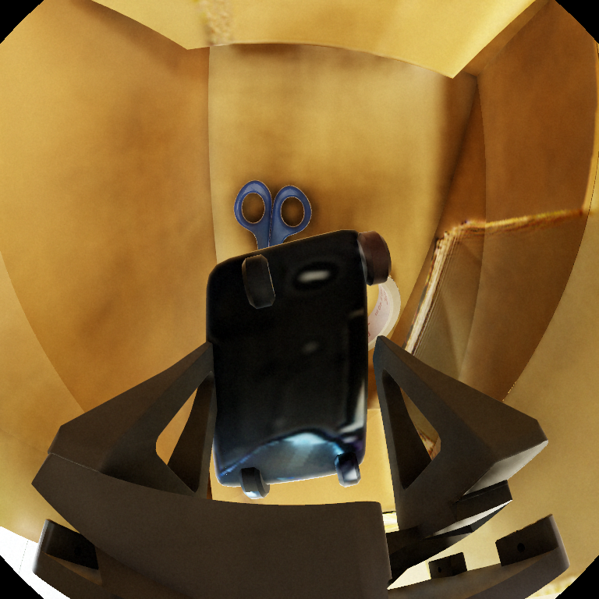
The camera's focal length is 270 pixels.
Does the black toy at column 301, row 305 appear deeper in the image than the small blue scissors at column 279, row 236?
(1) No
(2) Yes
(1)

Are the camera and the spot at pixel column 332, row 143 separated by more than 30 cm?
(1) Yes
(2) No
(2)

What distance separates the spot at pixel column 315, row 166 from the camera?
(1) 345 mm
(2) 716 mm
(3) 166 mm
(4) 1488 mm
(3)

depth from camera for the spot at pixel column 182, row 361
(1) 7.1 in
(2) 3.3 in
(2)

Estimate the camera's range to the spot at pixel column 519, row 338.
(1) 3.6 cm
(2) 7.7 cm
(2)

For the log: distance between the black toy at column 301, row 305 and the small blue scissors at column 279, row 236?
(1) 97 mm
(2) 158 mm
(1)

